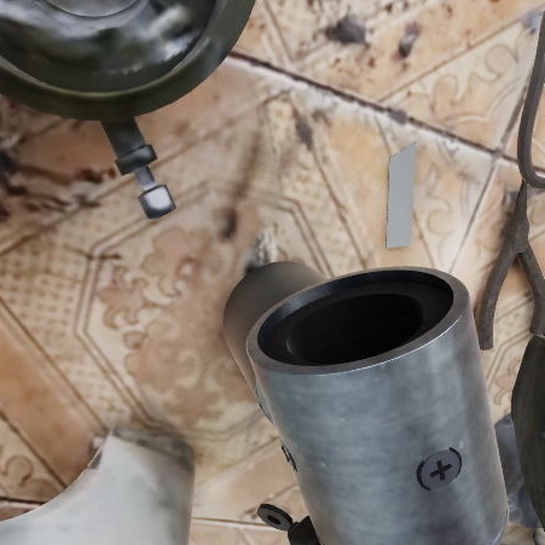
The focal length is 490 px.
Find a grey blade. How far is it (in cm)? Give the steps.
Position in the image: (403, 175)
Edge pixels: (397, 246), (402, 148)
Apparent size = sqrt((402 - 397)**2 + (246 - 148)**2) = 98 px
True size ~ 6.1 cm
Distance = focal length * true size / apparent size = 490 * 6.1 / 98 = 30.5 cm
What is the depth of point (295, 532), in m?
0.238
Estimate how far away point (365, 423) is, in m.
0.159
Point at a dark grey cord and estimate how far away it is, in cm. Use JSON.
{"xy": [521, 150], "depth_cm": 28.2}
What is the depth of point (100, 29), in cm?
20.0
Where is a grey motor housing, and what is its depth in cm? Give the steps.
Position in the image: (386, 457)
Edge pixels: (281, 449), (491, 411)
Apparent size = sqrt((491 - 281)**2 + (449 - 411)**2) = 213 px
True size ~ 7.8 cm
Distance = focal length * true size / apparent size = 490 * 7.8 / 213 = 17.9 cm
